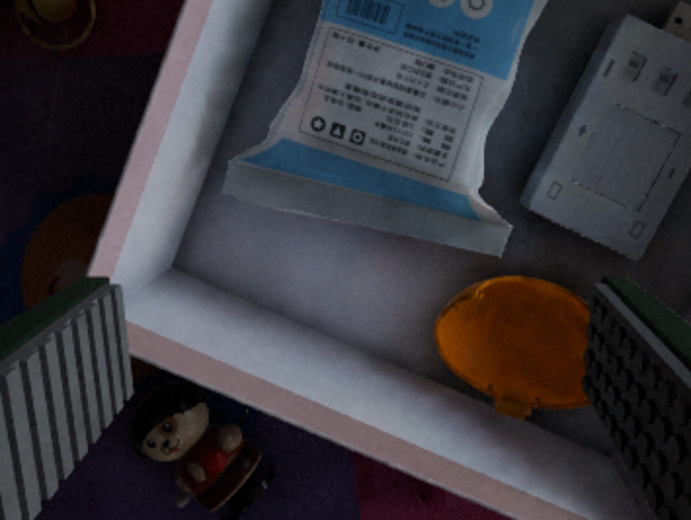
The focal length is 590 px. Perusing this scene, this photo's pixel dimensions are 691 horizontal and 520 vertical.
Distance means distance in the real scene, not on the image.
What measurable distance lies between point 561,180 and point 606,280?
103mm

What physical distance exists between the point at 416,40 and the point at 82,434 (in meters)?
0.129

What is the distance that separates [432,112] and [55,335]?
117 millimetres

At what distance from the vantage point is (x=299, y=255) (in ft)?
0.772

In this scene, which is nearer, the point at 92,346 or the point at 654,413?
the point at 654,413

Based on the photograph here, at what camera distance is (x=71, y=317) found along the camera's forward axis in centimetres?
9.6

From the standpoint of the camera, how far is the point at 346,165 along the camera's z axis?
7.17 inches

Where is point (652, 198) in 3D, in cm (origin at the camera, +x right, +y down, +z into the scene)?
(10.6, -2.1, 19.3)

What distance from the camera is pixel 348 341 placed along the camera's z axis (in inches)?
9.49

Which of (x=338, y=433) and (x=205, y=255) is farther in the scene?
(x=205, y=255)

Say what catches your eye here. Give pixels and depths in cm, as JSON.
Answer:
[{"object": "orange plastic toy shell", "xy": [504, 343], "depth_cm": 22.9}, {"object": "white usb charger", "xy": [647, 139], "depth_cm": 18.9}]

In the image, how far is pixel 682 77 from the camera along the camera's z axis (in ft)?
0.598

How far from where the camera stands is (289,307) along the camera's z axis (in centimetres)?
24.1

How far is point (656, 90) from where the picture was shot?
186 millimetres

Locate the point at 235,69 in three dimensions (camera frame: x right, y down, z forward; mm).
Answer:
(-39, -69, 209)

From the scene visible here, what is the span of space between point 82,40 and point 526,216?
0.597 ft

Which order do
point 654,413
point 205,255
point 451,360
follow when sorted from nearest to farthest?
point 654,413 → point 451,360 → point 205,255

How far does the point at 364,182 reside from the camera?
0.188 metres
